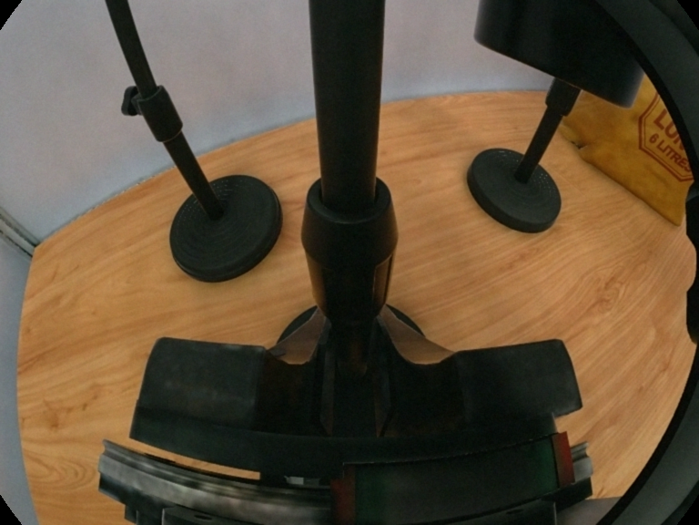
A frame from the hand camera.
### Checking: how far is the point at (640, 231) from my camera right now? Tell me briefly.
Depth: 9.5 inches.

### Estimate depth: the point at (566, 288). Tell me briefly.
Approximately 8.5 inches.

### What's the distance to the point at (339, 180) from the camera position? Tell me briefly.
2.1 inches.

